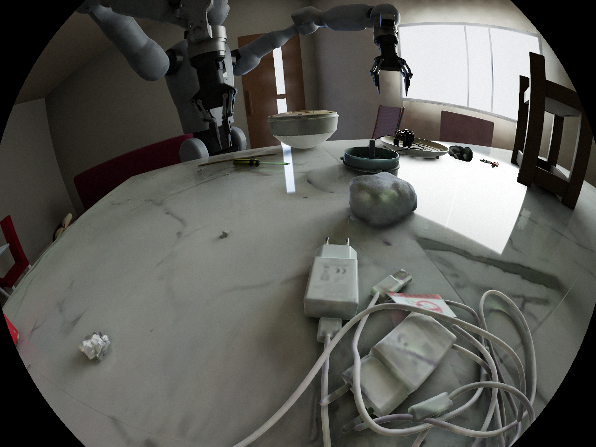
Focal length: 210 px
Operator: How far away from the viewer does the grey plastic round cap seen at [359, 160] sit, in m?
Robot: Roughly 0.341 meters.
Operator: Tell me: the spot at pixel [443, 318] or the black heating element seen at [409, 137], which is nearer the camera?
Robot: The spot at pixel [443, 318], by the look of it.
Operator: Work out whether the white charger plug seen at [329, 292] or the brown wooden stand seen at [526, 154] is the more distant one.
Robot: I'd go with the brown wooden stand.
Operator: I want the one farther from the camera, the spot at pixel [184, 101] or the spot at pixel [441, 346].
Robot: The spot at pixel [184, 101] sits farther back.
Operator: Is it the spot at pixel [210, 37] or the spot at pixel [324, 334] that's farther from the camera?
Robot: The spot at pixel [210, 37] is more distant.
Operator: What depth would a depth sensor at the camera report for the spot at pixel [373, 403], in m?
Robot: Around 0.067 meters.
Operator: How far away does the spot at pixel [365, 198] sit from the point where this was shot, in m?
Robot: It's roughly 0.207 meters from the lens.
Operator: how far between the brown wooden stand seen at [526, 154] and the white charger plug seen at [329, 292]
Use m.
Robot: About 0.571 meters, straight-line.
